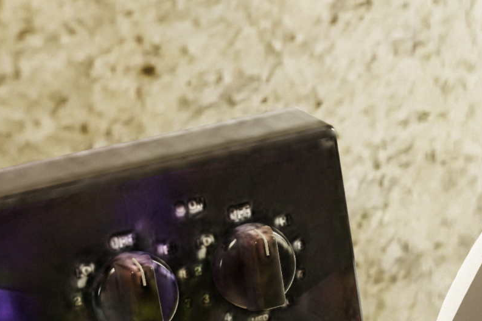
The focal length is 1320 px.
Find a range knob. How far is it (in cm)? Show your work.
Location: (249, 258)
Edges: (240, 306), (267, 224)
Size in the image = sqrt((267 - 240)^2 + (306 - 224)^2) = 86 px
True size: about 5.1 cm
Distance from the camera = focal length * true size / size in the image = 1320 * 5.1 / 86 = 78.3 cm
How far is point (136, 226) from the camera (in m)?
0.753
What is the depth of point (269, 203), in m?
0.780
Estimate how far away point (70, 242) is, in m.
0.741
